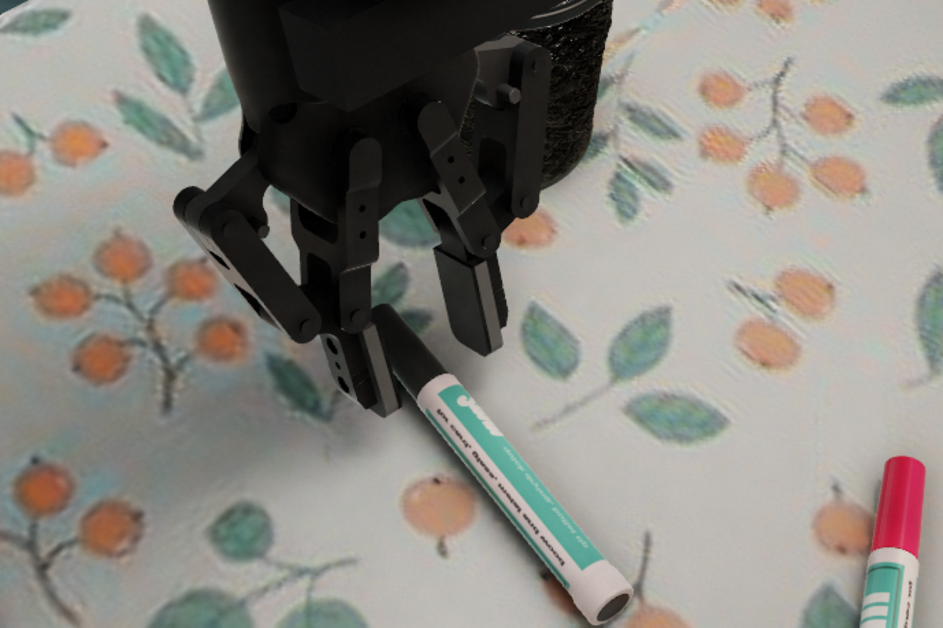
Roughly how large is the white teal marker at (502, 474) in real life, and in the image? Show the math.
Actual size ~ 10.3 cm
Opposite edges: (427, 384), (618, 613)
Size in the image = sqrt((618 - 427)**2 + (613 - 384)**2) = 298 px
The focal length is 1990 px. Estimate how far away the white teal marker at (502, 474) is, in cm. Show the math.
Depth = focal length * actual size / size in the image = 1990 * 10.3 / 298 = 68.8 cm
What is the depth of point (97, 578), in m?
0.648
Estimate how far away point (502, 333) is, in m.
0.716
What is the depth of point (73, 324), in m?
0.712
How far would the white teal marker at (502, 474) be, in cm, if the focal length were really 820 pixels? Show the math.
Depth = focal length * actual size / size in the image = 820 * 10.3 / 298 = 28.3 cm
